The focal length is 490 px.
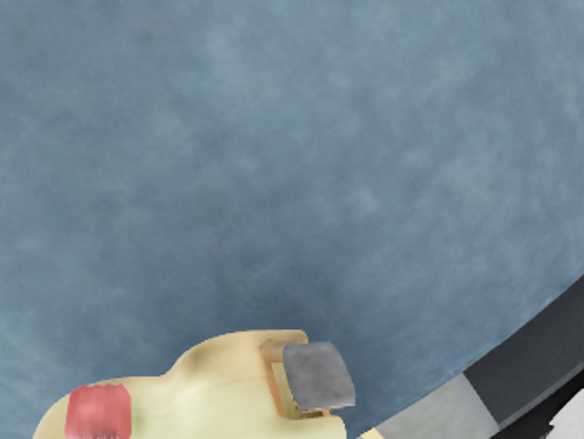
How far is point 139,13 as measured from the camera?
6.28 inches

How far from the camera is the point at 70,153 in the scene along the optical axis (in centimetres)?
17.4

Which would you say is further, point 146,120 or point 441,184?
point 441,184

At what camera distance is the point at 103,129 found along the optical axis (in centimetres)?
17.3

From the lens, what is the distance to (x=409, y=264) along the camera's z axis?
8.97 inches

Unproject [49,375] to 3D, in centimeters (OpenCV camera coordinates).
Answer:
(-11.8, 8.1, 21.4)

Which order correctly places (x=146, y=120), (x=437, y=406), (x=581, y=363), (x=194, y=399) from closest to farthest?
(x=194, y=399), (x=146, y=120), (x=581, y=363), (x=437, y=406)

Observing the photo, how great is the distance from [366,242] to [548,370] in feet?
0.691

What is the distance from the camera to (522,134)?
214 mm

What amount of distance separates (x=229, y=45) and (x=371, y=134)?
68 mm

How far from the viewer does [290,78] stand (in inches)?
7.15

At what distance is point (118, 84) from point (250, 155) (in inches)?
2.30

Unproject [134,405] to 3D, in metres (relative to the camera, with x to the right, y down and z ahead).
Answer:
(-0.029, 0.037, 0.087)

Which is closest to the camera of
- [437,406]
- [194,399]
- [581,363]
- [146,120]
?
[194,399]

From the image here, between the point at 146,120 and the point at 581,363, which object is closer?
the point at 146,120

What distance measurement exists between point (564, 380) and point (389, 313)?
7.13 inches

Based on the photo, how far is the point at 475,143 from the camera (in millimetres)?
210

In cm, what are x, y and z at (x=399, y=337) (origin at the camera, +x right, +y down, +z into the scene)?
(5.7, 6.1, 24.5)

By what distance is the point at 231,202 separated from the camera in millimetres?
196

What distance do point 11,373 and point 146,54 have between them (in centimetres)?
17.3

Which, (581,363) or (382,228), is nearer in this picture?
(382,228)

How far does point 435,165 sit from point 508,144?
0.134ft

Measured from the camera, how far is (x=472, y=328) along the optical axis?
0.256m
